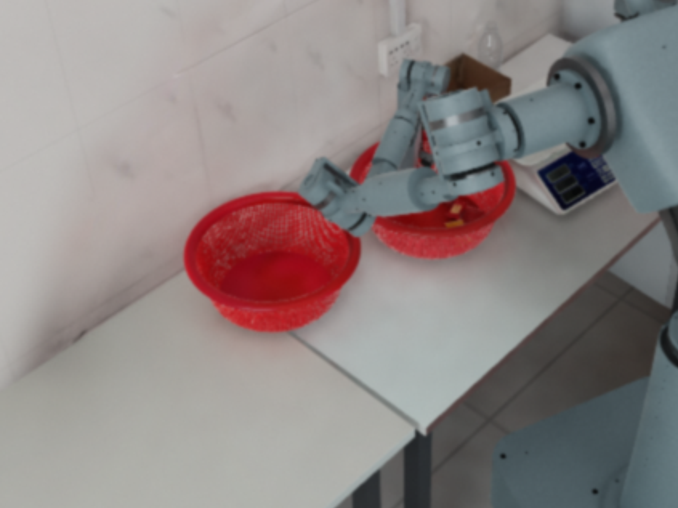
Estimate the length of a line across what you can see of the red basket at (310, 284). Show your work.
Actual span ≈ 32.4 cm
Opposite edges: (205, 215), (331, 305)
Apparent span = √((331 - 205)² + (305 - 215)²) = 155 px
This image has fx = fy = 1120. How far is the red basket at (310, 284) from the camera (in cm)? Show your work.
Depth = focal length · actual span / apparent span = 1120 · 32.4 / 155 = 234.1 cm
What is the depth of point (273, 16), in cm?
223.3
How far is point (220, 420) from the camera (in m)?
2.014
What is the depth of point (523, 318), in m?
2.185
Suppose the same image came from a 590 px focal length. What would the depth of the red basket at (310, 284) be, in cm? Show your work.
Depth = focal length · actual span / apparent span = 590 · 32.4 / 155 = 123.3 cm
